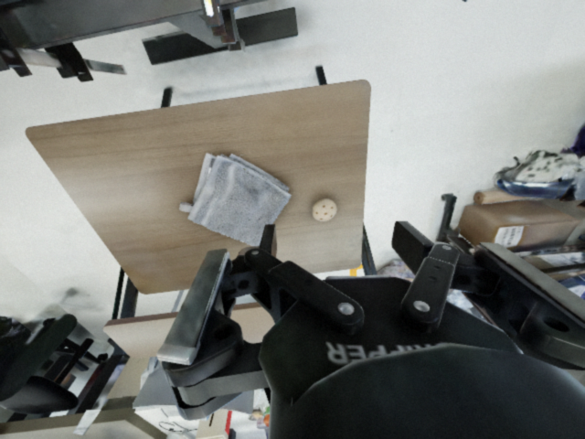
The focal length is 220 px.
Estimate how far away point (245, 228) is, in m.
0.497
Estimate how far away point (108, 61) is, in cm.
90.6
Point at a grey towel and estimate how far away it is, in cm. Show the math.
Pixel: (255, 197)
Edges: (198, 180), (274, 219)
Apparent size = sqrt((274 - 198)^2 + (219 - 180)^2) = 85 px
True size ≈ 17.9 cm
Depth = focal length * true size / apparent size = 220 * 17.9 / 85 = 46.3 cm
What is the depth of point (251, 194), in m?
0.463
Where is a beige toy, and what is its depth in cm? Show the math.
Pixel: (320, 210)
Edges: (312, 209), (336, 209)
Apparent size = 336 - 312 = 24 px
True size ≈ 5.2 cm
Depth = focal length * true size / apparent size = 220 * 5.2 / 24 = 47.7 cm
